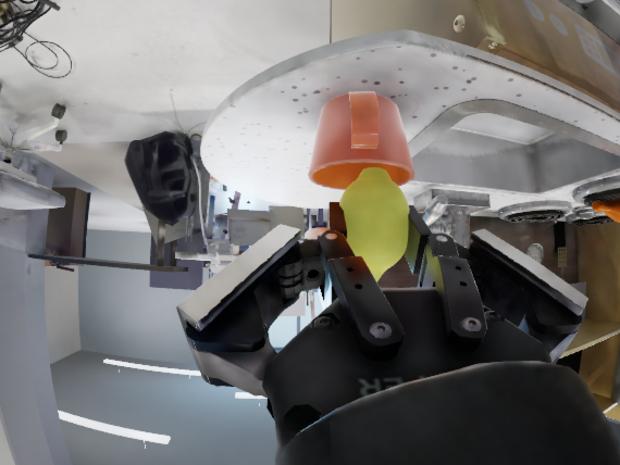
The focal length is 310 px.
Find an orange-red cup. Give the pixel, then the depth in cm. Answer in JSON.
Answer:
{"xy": [338, 146], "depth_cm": 14.4}

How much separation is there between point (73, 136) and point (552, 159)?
2017 millimetres

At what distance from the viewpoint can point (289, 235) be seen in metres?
0.117

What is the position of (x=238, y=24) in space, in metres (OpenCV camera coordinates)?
(-0.206, -0.579, 0.724)

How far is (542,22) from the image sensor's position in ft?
0.400

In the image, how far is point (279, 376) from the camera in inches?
2.72

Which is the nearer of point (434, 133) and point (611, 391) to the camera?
point (434, 133)

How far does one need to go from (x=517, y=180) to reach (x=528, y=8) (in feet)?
0.834

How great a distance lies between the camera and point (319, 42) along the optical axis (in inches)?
32.08

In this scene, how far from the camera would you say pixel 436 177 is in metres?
0.314

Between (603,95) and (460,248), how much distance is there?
157 mm

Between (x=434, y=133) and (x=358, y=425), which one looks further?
(x=434, y=133)

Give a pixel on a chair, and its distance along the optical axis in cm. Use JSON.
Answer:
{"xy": [23, 186], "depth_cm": 86.3}

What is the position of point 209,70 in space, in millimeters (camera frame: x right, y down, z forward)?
(-354, -559, 944)

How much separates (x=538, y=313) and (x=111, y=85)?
1360mm

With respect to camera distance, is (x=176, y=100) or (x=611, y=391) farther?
(x=176, y=100)

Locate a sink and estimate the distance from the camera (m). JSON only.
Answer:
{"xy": [538, 165], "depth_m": 0.321}

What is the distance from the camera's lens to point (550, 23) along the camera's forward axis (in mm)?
124

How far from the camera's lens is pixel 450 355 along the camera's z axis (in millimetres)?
72

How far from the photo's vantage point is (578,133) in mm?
153
